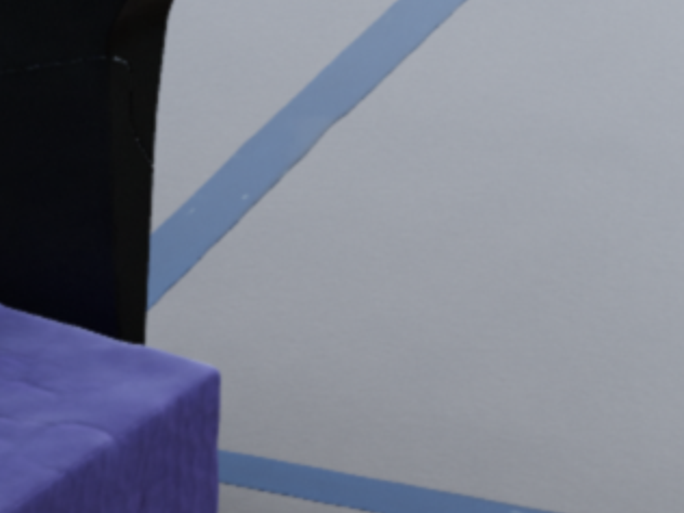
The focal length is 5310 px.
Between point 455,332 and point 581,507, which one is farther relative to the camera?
point 455,332

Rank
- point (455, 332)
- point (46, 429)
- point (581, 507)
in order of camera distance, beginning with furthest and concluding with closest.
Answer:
point (455, 332) > point (581, 507) > point (46, 429)

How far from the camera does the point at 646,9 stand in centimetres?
98.4

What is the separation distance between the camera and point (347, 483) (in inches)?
31.53

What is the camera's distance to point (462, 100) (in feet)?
3.089

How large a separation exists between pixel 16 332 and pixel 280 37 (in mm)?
269

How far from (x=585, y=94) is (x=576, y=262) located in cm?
7.4

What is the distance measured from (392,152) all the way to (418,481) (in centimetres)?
12.8

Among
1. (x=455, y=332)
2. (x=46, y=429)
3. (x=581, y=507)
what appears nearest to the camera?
(x=46, y=429)

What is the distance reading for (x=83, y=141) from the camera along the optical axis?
718 millimetres

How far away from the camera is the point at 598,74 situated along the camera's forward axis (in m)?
0.954

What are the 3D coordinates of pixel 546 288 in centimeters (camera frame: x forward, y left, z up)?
(86.8, -3.3, -0.5)

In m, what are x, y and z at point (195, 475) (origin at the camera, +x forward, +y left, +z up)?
(0.697, 0.019, -0.029)

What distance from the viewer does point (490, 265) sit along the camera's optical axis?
34.50 inches

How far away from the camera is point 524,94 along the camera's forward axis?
0.945 metres

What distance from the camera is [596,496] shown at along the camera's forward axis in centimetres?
79.9

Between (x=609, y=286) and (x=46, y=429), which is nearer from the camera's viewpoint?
(x=46, y=429)

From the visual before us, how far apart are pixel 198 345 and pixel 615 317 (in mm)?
69

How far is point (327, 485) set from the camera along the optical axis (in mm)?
800

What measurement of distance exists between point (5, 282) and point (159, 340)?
11.8 cm

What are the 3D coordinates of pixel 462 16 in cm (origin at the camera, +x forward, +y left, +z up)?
(97.9, -2.2, 4.4)

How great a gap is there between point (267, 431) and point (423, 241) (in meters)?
0.078

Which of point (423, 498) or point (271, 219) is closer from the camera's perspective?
point (423, 498)
